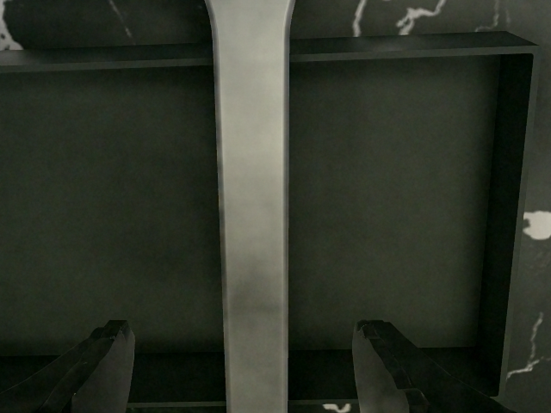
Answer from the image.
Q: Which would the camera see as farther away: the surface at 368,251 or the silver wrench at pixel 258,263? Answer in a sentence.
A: In this photo, of the surface at 368,251 and the silver wrench at pixel 258,263, the more distant one is the surface at 368,251.
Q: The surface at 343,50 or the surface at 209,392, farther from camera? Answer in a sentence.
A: Comparing the surface at 343,50 with the surface at 209,392, the object at greater depth is the surface at 209,392.
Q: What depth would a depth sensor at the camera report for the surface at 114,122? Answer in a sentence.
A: Looking through the camera, the surface at 114,122 is about 0.178 m away.
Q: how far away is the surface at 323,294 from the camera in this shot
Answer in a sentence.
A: The surface at 323,294 lies at roughly 0.197 m from the camera.
